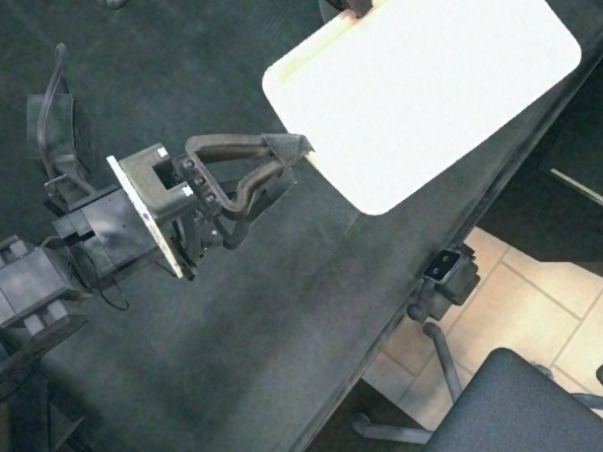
Is the spot at pixel 241,305 further back in the scene than the spot at pixel 154,196?
A: No B: Yes
=> B
Depth to the spot at pixel 205,374, please.
A: 79.5cm B: 140.7cm C: 44.9cm
=> C
The spot at pixel 377,122 nearer to the lens than the spot at pixel 140,335?
A: No B: Yes
=> B
The spot at pixel 227,150 — depth?
A: 34.1cm B: 50.7cm C: 23.0cm D: 75.3cm
=> C
Does the gap between the lens and the spot at pixel 290,426 exceed 28cm?
A: Yes B: No
=> A
